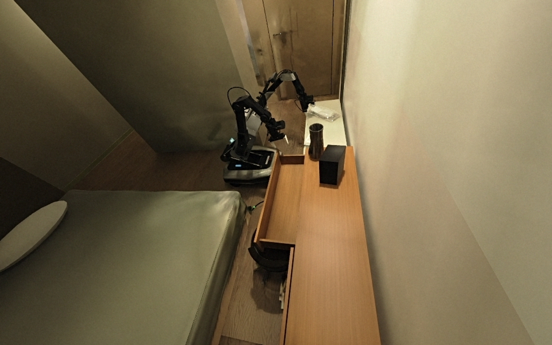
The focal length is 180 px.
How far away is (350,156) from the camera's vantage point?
116.5 cm

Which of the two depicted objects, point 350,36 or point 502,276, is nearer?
point 502,276

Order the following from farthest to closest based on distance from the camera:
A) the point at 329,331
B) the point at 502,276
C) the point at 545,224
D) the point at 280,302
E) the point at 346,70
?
the point at 346,70
the point at 280,302
the point at 329,331
the point at 502,276
the point at 545,224

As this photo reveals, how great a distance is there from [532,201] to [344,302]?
67.1cm

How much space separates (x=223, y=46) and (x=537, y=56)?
76.93 inches

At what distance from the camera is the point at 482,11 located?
0.854 feet

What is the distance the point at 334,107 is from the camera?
6.037 feet

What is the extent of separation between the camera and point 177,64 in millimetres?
1853

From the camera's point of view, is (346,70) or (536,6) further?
(346,70)

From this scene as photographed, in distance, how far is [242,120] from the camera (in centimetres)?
122.7

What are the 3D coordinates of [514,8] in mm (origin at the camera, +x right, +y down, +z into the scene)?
(287, -197, 217)

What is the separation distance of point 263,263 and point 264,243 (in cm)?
12.8

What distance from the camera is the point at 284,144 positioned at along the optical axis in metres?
2.495

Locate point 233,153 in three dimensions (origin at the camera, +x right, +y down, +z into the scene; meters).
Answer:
(-0.343, -0.151, 1.460)

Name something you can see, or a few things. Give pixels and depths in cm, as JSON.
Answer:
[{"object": "smoky ribbed vase", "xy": [315, 136], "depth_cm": 105.3}, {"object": "clear plastic package", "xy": [319, 109], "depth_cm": 182.7}, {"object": "dark box", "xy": [331, 154], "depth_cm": 94.7}]

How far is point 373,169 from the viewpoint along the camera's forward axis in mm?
825

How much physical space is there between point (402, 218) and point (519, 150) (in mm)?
367

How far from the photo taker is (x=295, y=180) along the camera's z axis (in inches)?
51.08
